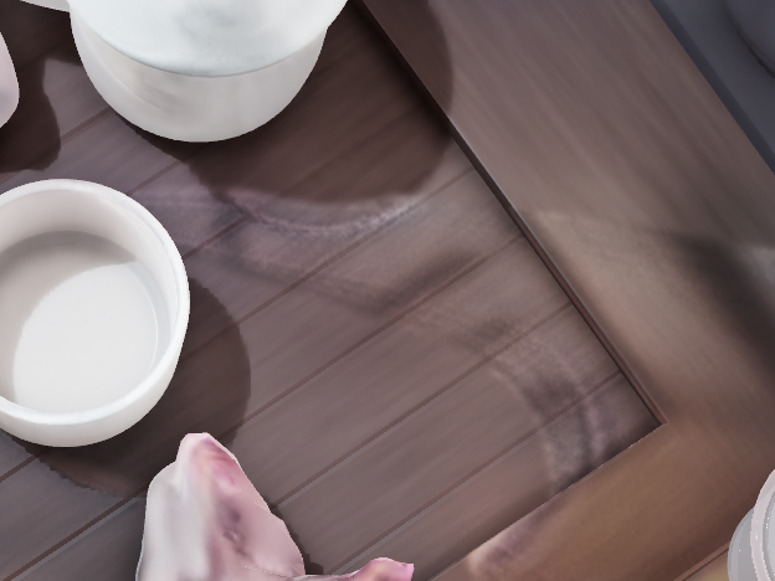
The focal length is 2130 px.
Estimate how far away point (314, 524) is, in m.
0.691
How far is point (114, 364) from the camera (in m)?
0.692
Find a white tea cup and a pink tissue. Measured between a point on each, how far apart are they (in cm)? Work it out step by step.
White tea cup: pixel (85, 307), depth ~ 69.5 cm
Pink tissue: pixel (224, 545), depth ~ 64.9 cm
Gap in the image plane ~ 8.7 cm
Depth gap = 69.5 - 64.9 = 4.6 cm
Straight-line distance = sqrt(gap in the image plane**2 + depth gap**2) = sqrt(8.7**2 + 4.6**2) = 9.8 cm
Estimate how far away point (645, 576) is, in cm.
68.9
